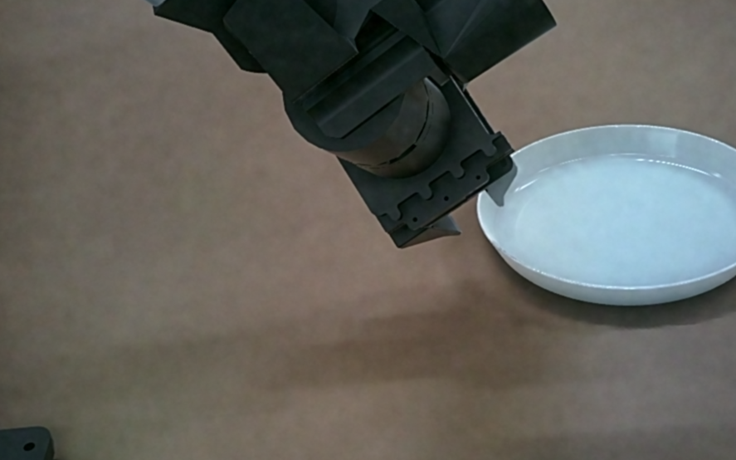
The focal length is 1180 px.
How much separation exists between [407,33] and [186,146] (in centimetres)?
42.7

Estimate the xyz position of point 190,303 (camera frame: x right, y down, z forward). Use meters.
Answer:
(-0.111, 0.046, 0.736)

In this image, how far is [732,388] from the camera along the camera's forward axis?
62.0 cm

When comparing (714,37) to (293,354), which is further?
(714,37)

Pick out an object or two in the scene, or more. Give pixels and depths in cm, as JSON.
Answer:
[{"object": "plate", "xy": [566, 198], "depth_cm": 78.0}]

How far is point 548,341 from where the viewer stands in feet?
2.188

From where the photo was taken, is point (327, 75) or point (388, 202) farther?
point (388, 202)

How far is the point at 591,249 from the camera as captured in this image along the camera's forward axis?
28.73 inches

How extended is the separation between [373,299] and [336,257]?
0.174 ft

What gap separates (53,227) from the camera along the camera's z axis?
828 millimetres

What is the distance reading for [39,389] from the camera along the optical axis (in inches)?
26.92

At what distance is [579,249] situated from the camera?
0.731m

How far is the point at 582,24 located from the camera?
39.36 inches

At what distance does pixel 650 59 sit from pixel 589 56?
1.89 inches

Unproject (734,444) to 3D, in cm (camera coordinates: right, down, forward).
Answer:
(18.3, 10.7, 58.7)

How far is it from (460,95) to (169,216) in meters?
0.286

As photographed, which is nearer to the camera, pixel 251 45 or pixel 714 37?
pixel 251 45

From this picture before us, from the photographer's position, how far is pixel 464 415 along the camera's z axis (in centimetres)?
62.6
